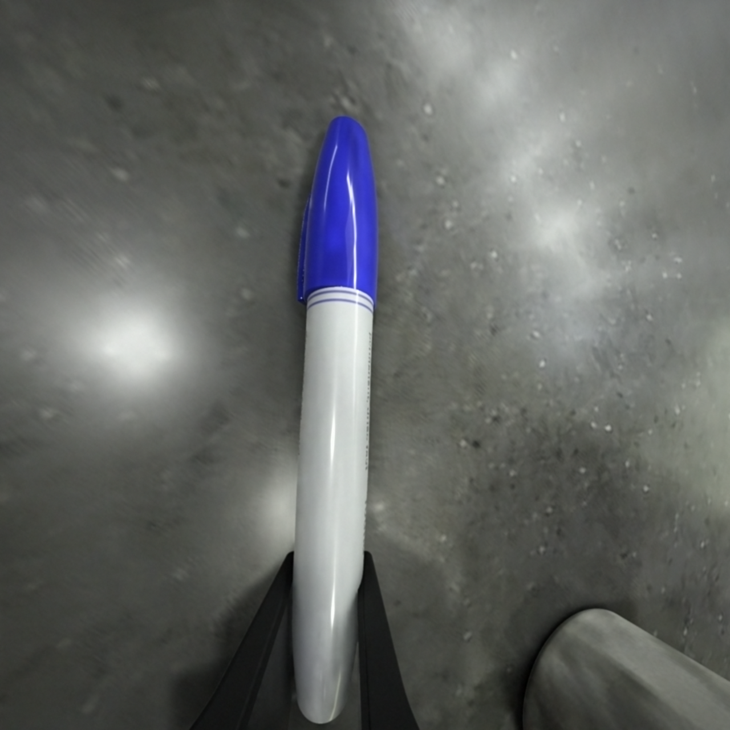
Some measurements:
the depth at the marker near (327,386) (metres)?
0.064 meters.
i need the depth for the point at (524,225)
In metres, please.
0.121 meters.
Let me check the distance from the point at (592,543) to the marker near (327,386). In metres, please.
0.142 meters.
